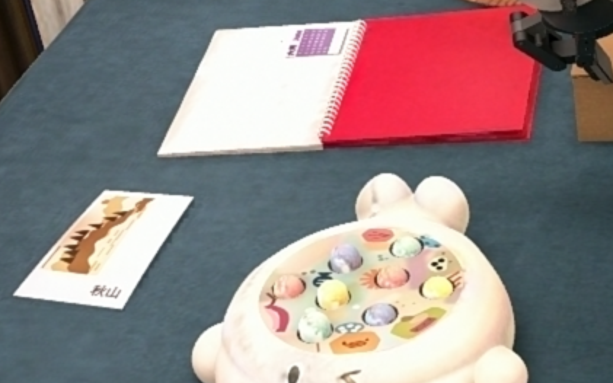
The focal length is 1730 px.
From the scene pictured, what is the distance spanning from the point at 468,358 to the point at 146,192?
396 mm

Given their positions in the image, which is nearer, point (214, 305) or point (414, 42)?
point (214, 305)

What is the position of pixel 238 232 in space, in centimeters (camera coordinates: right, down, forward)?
(-5.3, 3.2, 135.2)

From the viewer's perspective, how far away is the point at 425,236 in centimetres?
121.7

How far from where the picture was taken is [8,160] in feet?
4.926

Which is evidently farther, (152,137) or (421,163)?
(152,137)

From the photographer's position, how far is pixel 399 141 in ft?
4.649

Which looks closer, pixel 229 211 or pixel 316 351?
pixel 316 351

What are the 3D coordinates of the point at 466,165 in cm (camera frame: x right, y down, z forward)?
(12.7, -2.1, 137.8)

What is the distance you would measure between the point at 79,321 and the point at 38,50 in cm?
85.0

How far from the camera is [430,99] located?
145.5cm

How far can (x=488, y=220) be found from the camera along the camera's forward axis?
1309 mm

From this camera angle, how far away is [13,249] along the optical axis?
1383mm

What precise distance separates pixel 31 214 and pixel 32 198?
24 mm

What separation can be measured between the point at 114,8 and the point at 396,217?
0.568 meters

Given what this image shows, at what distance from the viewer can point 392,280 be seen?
117.5 centimetres

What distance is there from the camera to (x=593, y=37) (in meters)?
1.210
